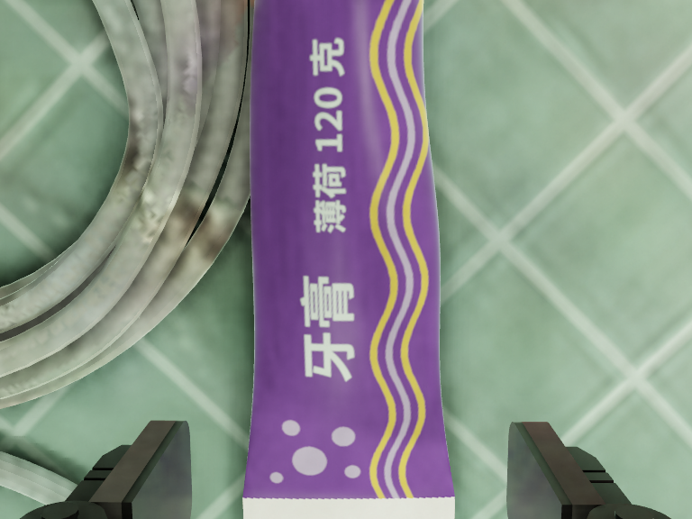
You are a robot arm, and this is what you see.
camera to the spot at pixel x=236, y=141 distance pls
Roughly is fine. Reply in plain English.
That's 17 centimeters.

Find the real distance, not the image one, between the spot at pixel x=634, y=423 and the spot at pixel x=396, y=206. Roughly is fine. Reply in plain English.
About 9 centimeters, straight-line.

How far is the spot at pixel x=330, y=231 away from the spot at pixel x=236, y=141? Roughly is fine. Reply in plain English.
Around 3 centimeters, point to point.

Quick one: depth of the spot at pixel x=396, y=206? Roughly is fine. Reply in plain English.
Somewhere near 15 centimeters.

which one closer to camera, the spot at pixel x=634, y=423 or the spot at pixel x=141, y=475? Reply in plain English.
The spot at pixel x=141, y=475, it seems.

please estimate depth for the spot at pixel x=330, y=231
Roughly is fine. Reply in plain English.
Approximately 15 centimeters.

